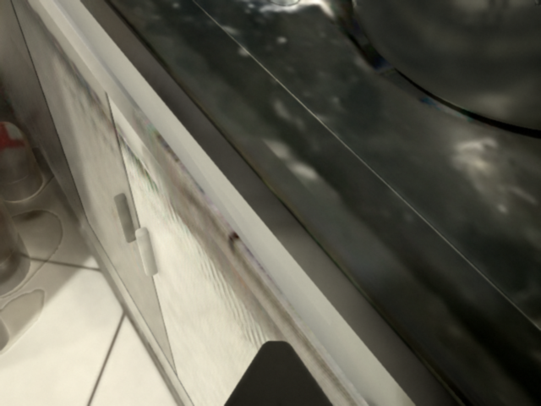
What's the left-right separation from the fingertips to the spot at pixel column 508, row 121 in mm?
Answer:
right 110 mm
The spot at pixel column 483, row 60 sideways from the fingers: how far in mm?
Answer:
right 91 mm
how far ahead of the gripper tips is the spot at pixel column 493, row 5 along its axis
In mm, please.
Answer:
169 mm
The spot at pixel column 493, row 5 is the target. How far do I shift sideways and vertically to align in mm?
Answer:
right 88 mm, then up 44 mm
Estimate how much forward motion is left before the fingertips draw level with the spot at pixel column 483, row 60. In mm, please.
Answer:
178 mm
Suppose you drive the end effector forward by 300 mm. Would you still come up short of the spot at pixel column 508, row 121?
Answer:
no
